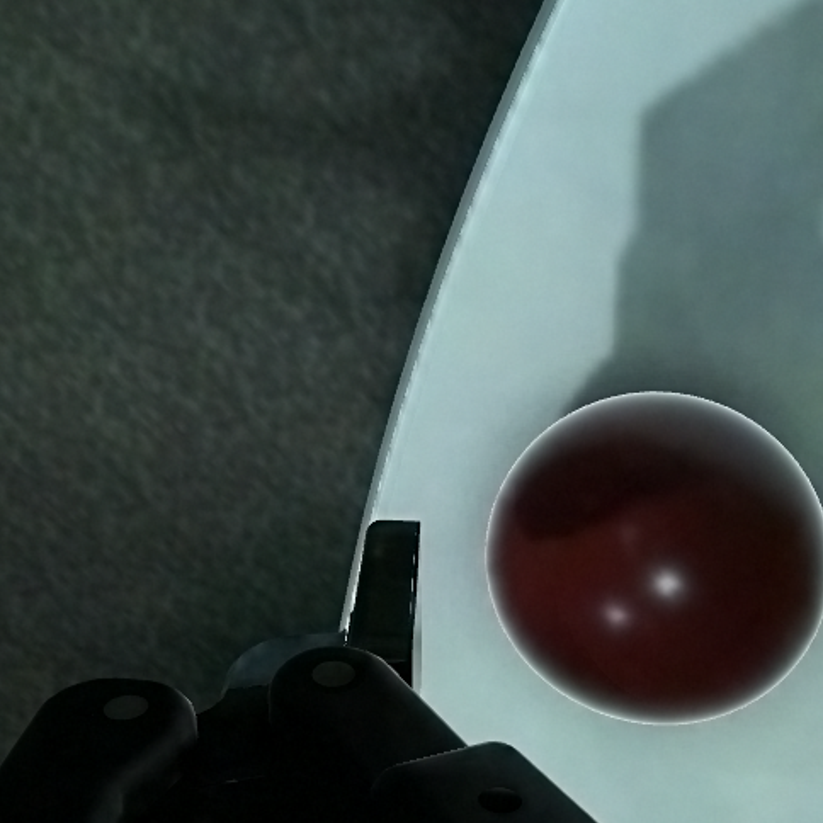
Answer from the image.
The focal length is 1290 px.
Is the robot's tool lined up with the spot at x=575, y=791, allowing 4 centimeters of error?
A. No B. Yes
A.
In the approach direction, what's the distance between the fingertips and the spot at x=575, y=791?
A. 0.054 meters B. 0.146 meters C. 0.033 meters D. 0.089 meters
A.
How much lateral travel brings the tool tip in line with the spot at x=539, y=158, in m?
left by 0.016 meters
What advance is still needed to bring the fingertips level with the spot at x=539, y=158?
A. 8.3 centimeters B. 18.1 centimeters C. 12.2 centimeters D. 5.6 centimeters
D.
